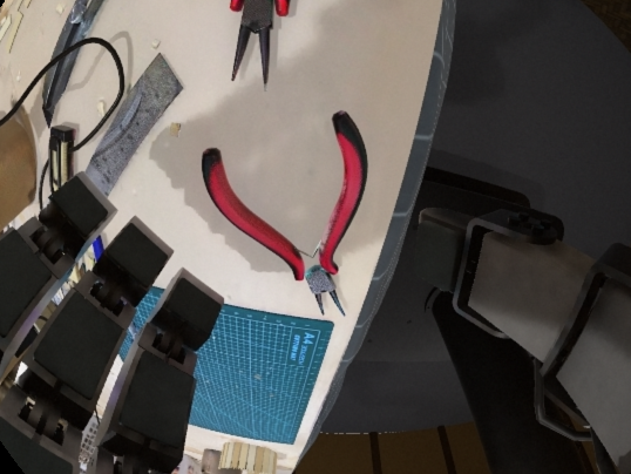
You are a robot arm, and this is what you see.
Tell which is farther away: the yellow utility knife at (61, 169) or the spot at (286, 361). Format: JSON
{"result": "spot at (286, 361)"}
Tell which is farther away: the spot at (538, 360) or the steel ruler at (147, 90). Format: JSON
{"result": "steel ruler at (147, 90)"}
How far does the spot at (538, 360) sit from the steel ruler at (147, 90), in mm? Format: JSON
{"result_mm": 199}
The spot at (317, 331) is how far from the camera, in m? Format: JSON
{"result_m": 0.189}
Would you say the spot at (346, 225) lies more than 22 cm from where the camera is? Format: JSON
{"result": false}
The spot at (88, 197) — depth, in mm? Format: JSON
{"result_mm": 80}
